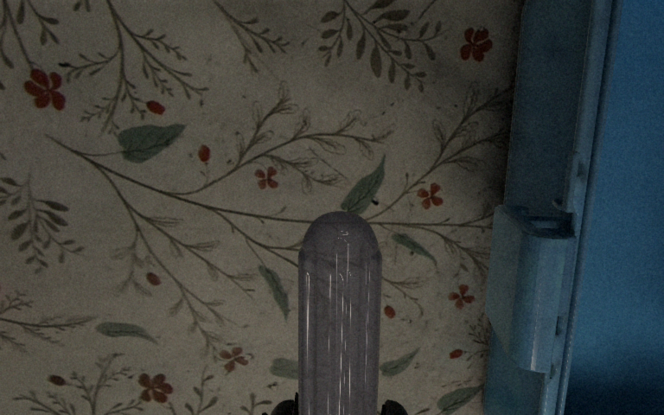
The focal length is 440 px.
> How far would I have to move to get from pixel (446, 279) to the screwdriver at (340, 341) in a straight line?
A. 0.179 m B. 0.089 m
A
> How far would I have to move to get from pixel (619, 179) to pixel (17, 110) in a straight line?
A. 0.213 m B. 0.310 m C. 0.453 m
B
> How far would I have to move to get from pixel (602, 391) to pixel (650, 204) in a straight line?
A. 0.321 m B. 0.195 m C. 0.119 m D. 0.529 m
C
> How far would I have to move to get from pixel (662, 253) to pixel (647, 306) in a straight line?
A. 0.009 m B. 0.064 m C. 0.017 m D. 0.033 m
D
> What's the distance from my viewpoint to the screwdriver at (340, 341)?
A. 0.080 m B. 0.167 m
A
